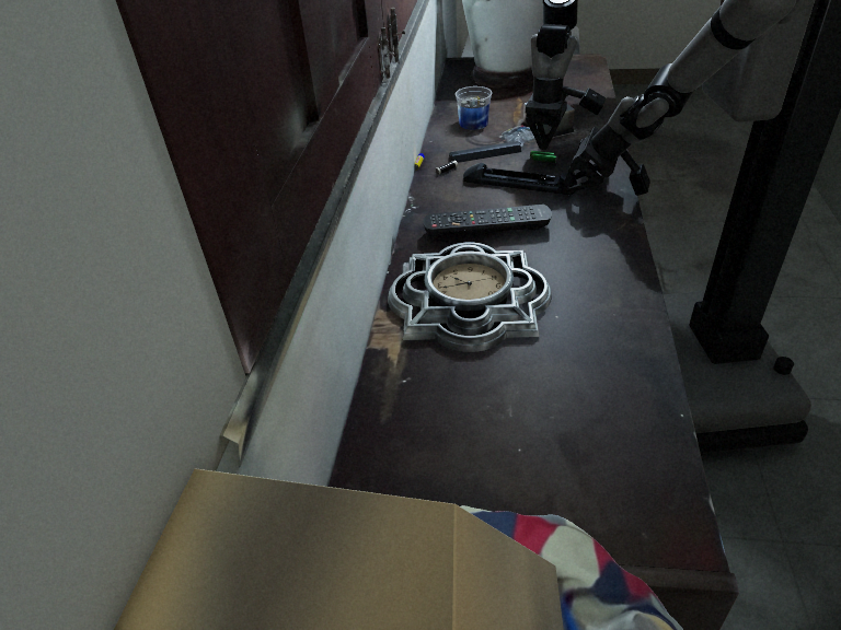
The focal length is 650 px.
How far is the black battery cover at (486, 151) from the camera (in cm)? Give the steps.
Real size ≈ 15.0 cm
Endpoints: (452, 157), (521, 146)
Size in pixels = sqrt((521 - 452)^2 + (157 - 146)^2) = 70 px
Depth = focal length * real size / size in pixels = 650 * 15.0 / 70 = 139.3 cm
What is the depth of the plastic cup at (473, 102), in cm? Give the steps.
Real size ≈ 10.5 cm
Endpoints: (473, 86), (473, 130)
Size in pixels = 130 - 86 = 44 px
Depth = focal length * real size / size in pixels = 650 * 10.5 / 44 = 155.1 cm
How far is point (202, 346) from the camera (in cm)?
44.3
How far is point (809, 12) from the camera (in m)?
1.089
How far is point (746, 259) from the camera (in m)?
1.466
